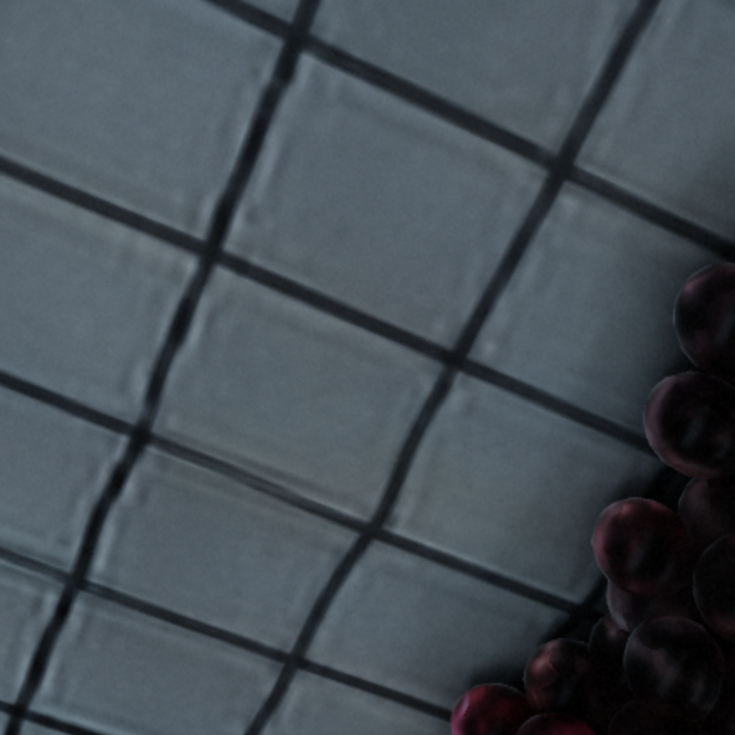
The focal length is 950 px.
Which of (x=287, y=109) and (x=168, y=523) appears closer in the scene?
(x=287, y=109)

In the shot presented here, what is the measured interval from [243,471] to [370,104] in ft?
0.234

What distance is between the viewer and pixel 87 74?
0.503 feet

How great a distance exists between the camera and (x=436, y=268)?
0.165 m

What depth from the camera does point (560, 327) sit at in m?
0.168

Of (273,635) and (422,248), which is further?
(273,635)

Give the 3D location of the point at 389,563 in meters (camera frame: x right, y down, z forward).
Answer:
(0.004, 0.039, 0.188)

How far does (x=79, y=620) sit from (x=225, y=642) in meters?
0.030

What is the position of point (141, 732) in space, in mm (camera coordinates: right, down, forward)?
(-49, 79, 205)

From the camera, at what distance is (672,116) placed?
154 mm

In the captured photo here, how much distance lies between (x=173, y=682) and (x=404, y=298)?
9.7 centimetres

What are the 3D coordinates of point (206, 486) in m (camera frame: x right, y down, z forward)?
(-0.031, 0.023, 0.182)

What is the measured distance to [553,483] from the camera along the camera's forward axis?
0.180 metres

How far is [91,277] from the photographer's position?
16.6 cm

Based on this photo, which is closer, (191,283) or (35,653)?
(191,283)

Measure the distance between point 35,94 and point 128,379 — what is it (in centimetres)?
5.0

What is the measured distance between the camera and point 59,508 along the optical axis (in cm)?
18.4

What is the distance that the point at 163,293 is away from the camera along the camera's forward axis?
0.548 ft

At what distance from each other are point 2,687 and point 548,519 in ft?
0.391

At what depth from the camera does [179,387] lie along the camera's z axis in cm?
17.4

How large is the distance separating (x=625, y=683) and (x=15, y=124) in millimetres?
146
